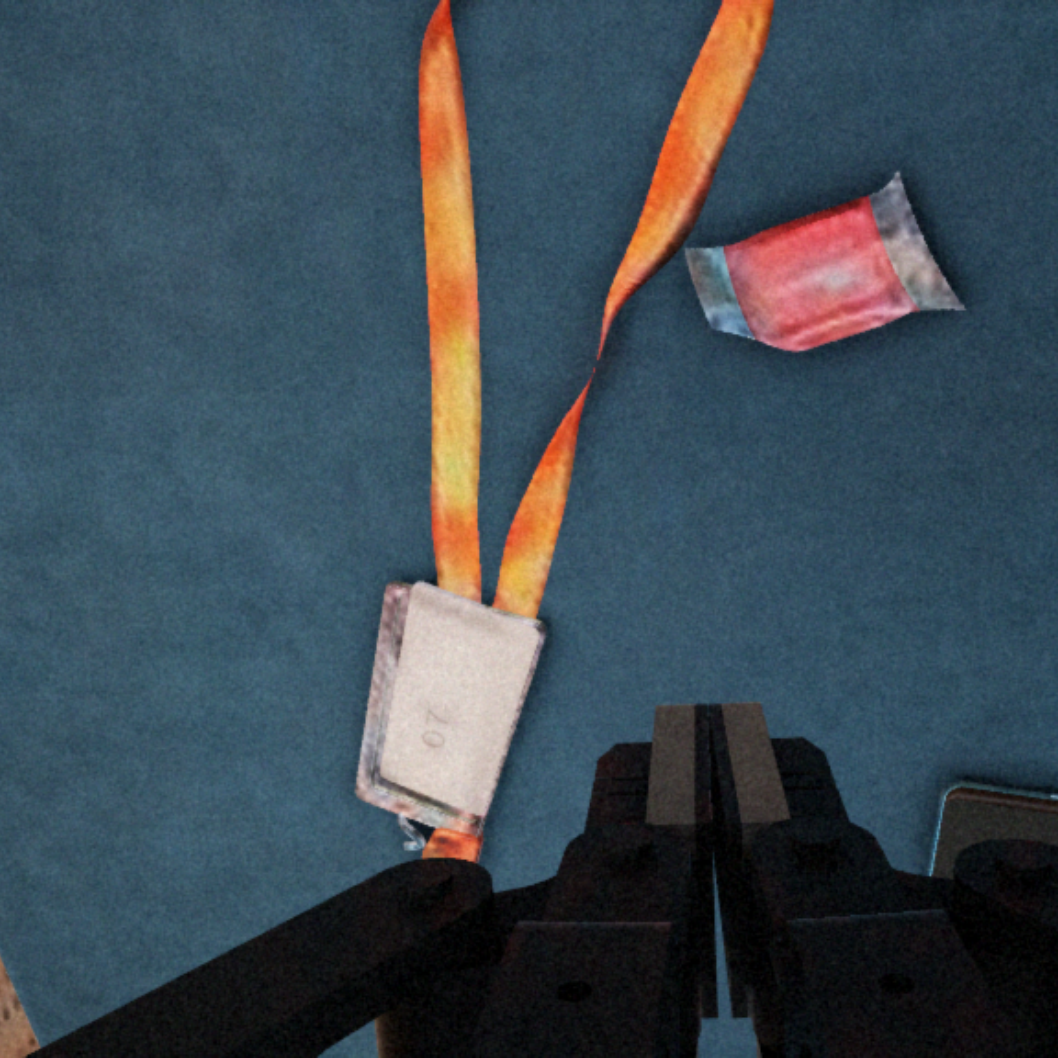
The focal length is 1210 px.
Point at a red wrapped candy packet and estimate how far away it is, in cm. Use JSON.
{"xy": [805, 294], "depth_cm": 35.3}
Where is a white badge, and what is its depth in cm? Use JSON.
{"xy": [458, 759], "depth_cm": 45.1}
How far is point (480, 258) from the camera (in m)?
0.383
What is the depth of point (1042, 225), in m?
0.345
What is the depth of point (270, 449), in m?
0.425
